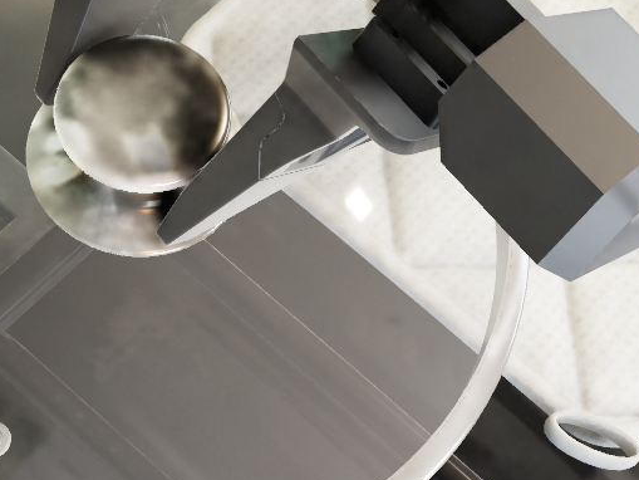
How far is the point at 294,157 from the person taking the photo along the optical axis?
34.2 cm

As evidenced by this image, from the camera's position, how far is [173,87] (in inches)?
14.60

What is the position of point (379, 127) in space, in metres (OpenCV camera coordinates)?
(0.011, -0.021, 0.313)

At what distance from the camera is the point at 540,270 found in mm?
507

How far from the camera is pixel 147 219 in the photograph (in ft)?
1.241

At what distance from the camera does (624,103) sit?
30.3 centimetres

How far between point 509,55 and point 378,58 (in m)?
0.035

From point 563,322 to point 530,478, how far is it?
8.4 centimetres

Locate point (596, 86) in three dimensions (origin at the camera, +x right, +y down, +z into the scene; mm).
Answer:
(49, -27, 300)

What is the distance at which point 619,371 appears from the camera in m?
0.495

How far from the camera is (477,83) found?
0.984 ft

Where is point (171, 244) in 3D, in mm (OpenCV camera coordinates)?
(-32, 1, 373)

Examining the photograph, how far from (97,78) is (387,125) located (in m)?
0.083

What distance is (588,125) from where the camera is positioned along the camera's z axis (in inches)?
11.66

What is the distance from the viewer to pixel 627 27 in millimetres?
337
